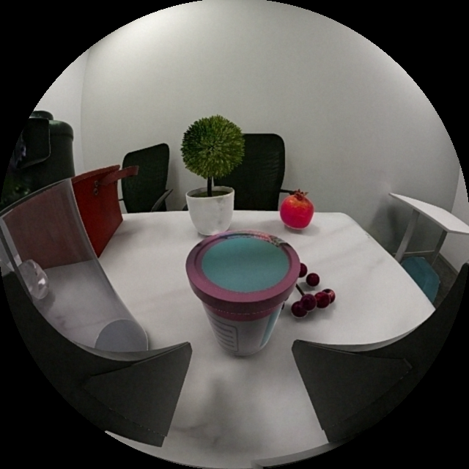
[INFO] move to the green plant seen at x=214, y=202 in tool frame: 4.1 cm left; 8.8 cm up; 20.8 cm forward
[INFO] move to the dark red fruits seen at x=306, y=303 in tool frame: 6.6 cm right; 0.0 cm up; 4.7 cm forward
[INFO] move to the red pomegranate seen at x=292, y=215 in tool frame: 11.0 cm right; 6.3 cm up; 23.6 cm forward
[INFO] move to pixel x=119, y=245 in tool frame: 26.1 cm left; 0.6 cm up; 21.2 cm forward
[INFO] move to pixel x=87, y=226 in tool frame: 29.1 cm left; 6.1 cm up; 14.9 cm forward
